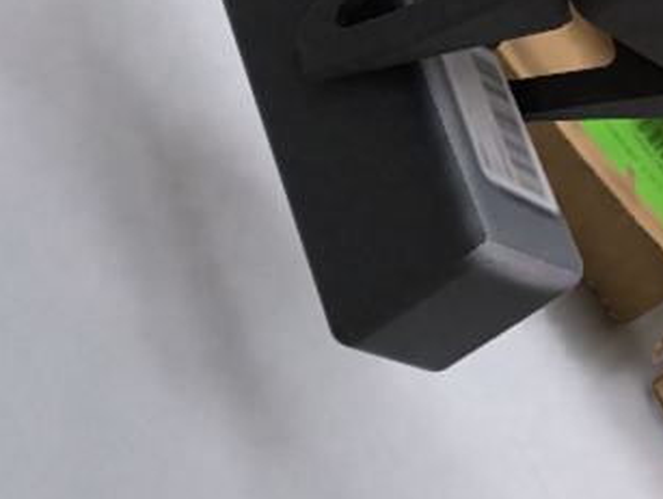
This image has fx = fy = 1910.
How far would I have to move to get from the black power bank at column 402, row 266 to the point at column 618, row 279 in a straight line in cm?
30.7
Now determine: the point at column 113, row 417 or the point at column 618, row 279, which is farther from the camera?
point at column 618, row 279
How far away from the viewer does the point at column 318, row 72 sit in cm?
47.3
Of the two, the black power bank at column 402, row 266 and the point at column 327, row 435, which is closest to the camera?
black power bank at column 402, row 266
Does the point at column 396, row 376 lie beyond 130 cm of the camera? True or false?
false
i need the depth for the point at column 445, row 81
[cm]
46.0
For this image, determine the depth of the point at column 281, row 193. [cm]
59.8
